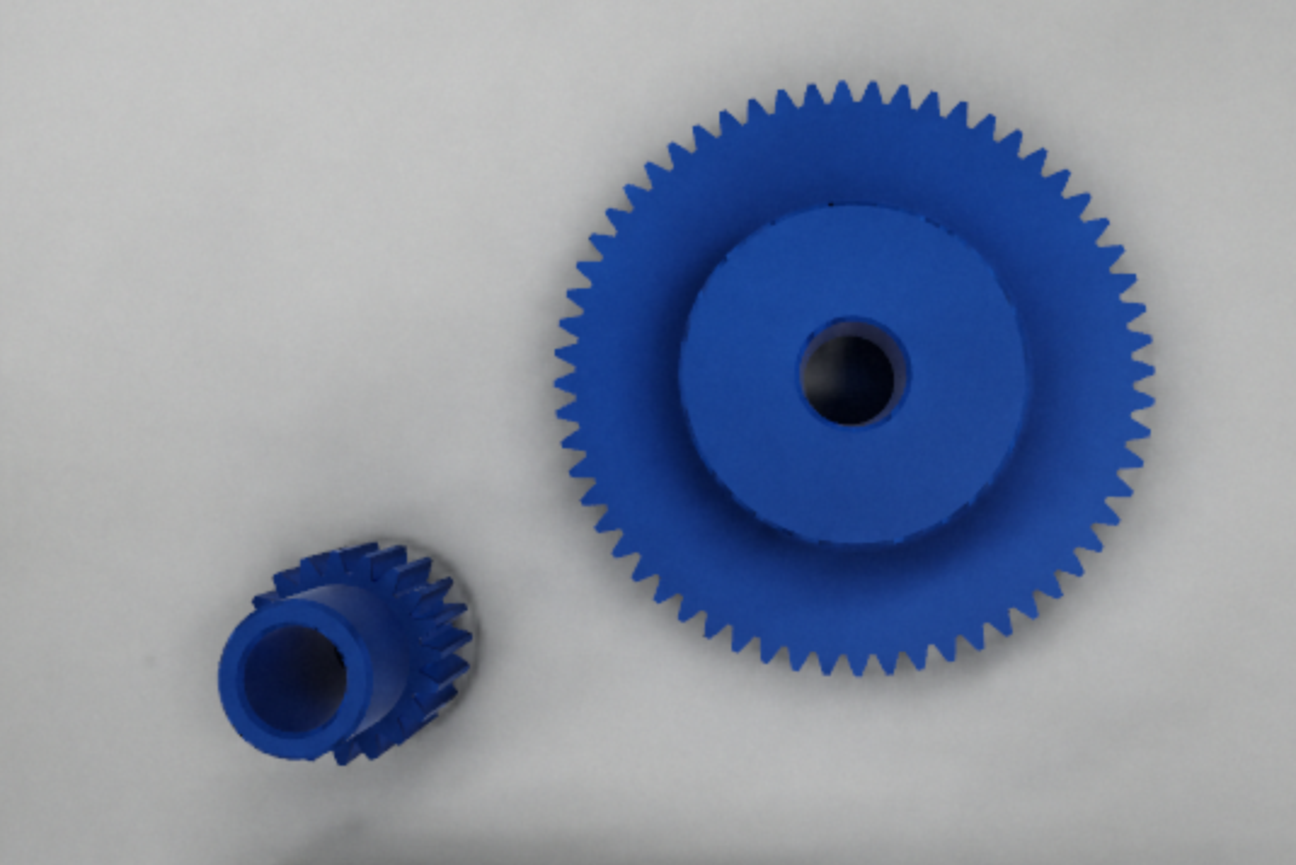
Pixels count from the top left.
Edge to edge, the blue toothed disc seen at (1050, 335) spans 6.1 centimetres.
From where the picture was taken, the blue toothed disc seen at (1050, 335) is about 11.8 centimetres away.
